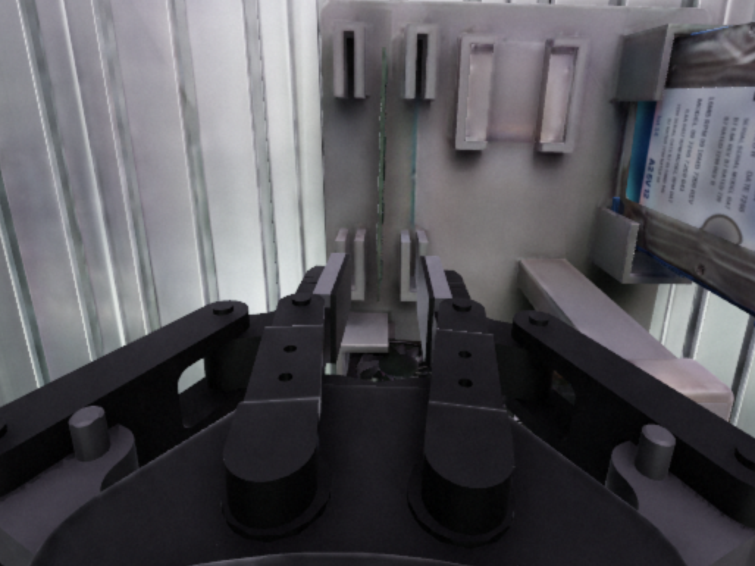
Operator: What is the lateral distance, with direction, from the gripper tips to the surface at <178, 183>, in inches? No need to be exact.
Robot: left: 5 inches
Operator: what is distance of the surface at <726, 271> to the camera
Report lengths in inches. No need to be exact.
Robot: 7 inches
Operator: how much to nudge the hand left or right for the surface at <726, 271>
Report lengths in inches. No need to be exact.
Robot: right: 5 inches
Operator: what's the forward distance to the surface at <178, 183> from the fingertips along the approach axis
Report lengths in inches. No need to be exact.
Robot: 5 inches
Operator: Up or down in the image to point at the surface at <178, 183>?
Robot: up
